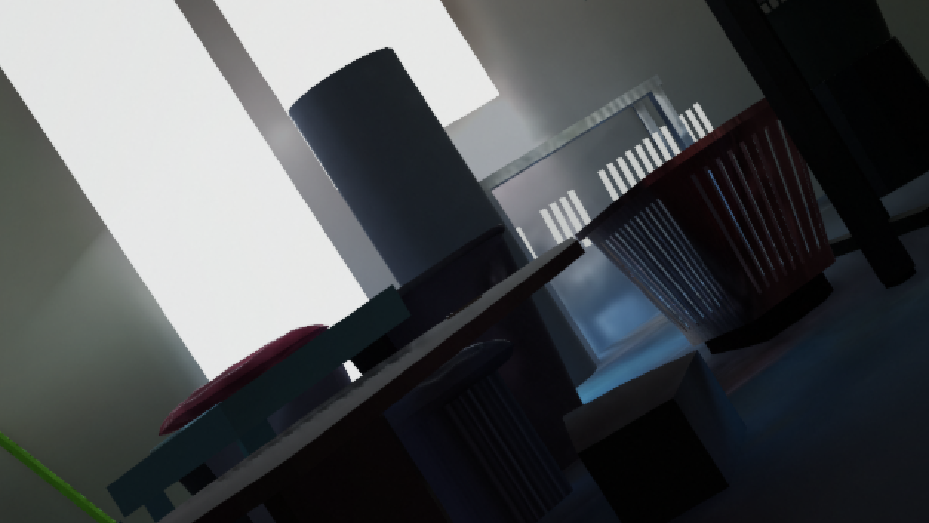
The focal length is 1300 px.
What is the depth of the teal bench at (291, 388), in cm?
177.2
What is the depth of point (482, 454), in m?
1.961
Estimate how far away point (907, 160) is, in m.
2.985
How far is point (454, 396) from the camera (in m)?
1.949
